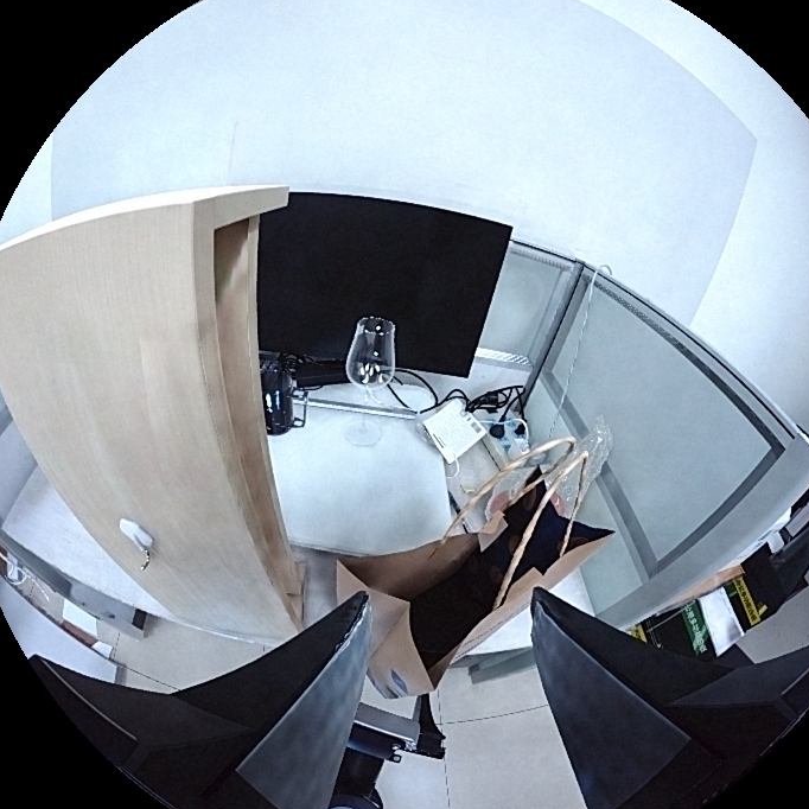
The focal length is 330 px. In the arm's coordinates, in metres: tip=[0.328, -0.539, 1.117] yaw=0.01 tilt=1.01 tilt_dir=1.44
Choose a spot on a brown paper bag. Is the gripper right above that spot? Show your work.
Brown paper bag: at (495, 573)
Where the gripper would land: (360, 696)
Error right in the image ≈ 0.135 m
Error up in the image ≈ 0.141 m
Image right, in the arm's axes = (cos(yaw), sin(yaw)) = (cos(0.01), sin(0.01)) = (1.000, 0.010)
Image up, in the arm's axes = (-sin(yaw), cos(yaw)) = (-0.010, 1.000)
Move = error right × image right + error up × image up = 0.135 × (1.000, 0.010) + 0.141 × (-0.010, 1.000) = (0.134, 0.142) m
Goal = tip + move = (0.328, -0.539) + (0.134, 0.142) = (0.462, -0.397) m
Distance to move = √(0.134² + 0.142²) = 0.195 m
Lined up (within 0.02 m)? 0.195 ≥ 0.02, so no
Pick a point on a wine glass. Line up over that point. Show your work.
Wine glass: at (378, 346)
Where the gripper would land: (360, 696)
Error right in the image ≈ -0.059 m, after correcting for the viewing angle (in raw pixels, the point is right of the landing spot)
Error up in the image ≈ 0.402 m
Image right, in the arm's axes = (cos(yaw), sin(yaw)) = (cos(0.01), sin(0.01)) = (1.000, 0.010)
Image up, in the arm's axes = (-sin(yaw), cos(yaw)) = (-0.010, 1.000)
Move = error right × image right + error up × image up = -0.059 × (1.000, 0.010) + 0.402 × (-0.010, 1.000) = (-0.063, 0.401) m
Goal = tip + move = (0.328, -0.539) + (-0.063, 0.401) = (0.265, -0.138) m
Distance to move = √((-0.063)² + 0.401²) = 0.406 m
Lined up before the move (within 0.02 m)? 0.406 ≥ 0.02, so no
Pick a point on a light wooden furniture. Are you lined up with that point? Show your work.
Light wooden furniture: at (80, 370)
Where the gripper would land: (360, 696)
Error right in the image ≈ -0.178 m
Error up in the image ≈ 0.051 m
Image right, in the arm's axes = (cos(yaw), sin(yaw)) = (cos(0.01), sin(0.01)) = (1.000, 0.010)
Image up, in the arm's axes = (-sin(yaw), cos(yaw)) = (-0.010, 1.000)
Move = error right × image right + error up × image up = -0.178 × (1.000, 0.010) + 0.051 × (-0.010, 1.000) = (-0.179, 0.049) m
Goal = tip + move = (0.328, -0.539) + (-0.179, 0.049) = (0.149, -0.490) m
Distance to move = √((-0.179)² + 0.049²) = 0.186 m
Lined up (within 0.02 m)? 0.186 ≥ 0.02, so no
